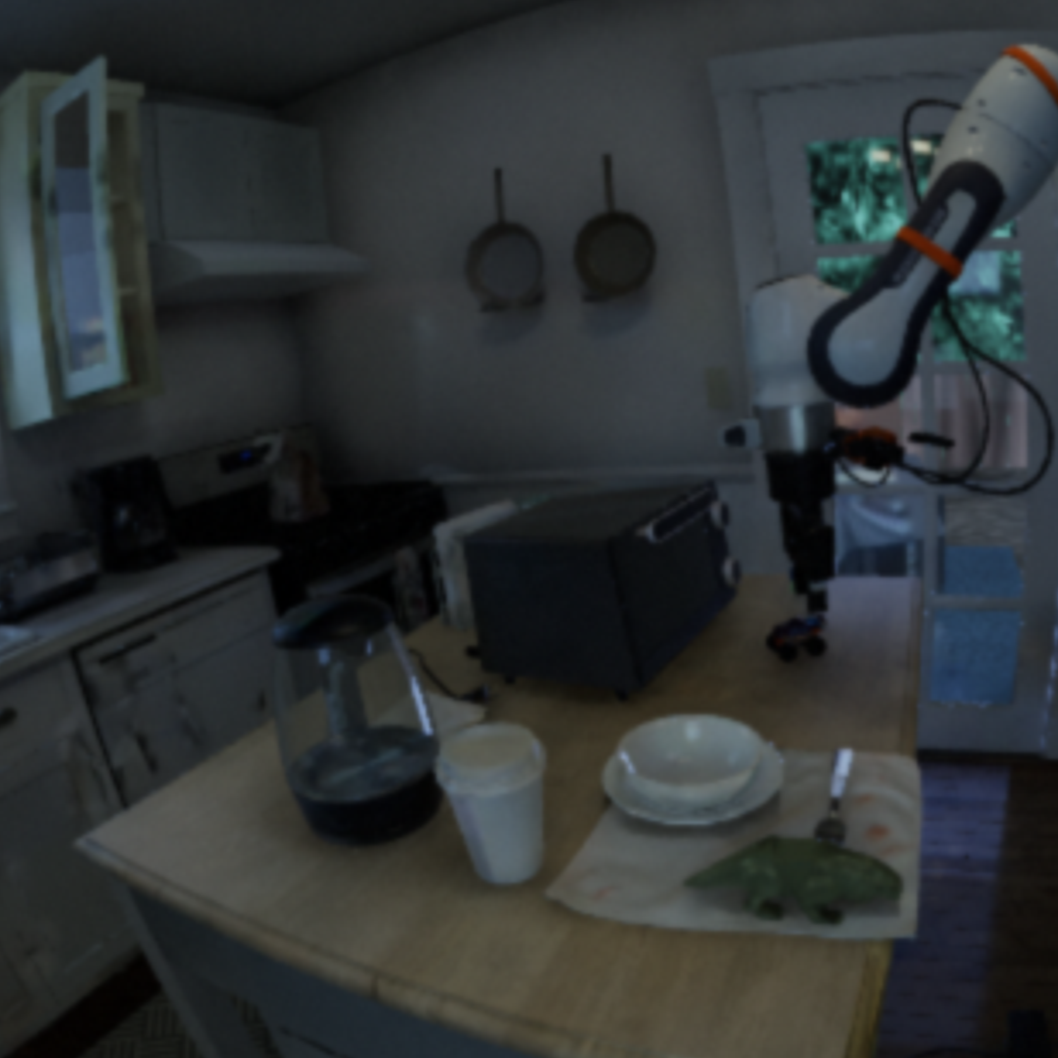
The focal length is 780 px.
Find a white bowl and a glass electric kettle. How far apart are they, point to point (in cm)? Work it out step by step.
White bowl: pixel (729, 753), depth ≈ 74.2 cm
Glass electric kettle: pixel (341, 712), depth ≈ 64.3 cm
Offset across the image ≈ 35.6 cm
Depth offset = 74.2 - 64.3 = 9.9 cm
Total distance = sqrt(offset across the image^2 + depth offset^2) = sqrt(35.6^2 + 9.9^2) = 37.0 cm
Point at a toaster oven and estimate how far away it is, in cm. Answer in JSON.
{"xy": [606, 602], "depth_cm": 88.6}
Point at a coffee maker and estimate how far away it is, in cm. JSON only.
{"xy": [115, 479], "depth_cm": 191.4}
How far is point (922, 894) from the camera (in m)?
1.693
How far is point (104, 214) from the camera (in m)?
1.478
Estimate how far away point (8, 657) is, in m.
1.322
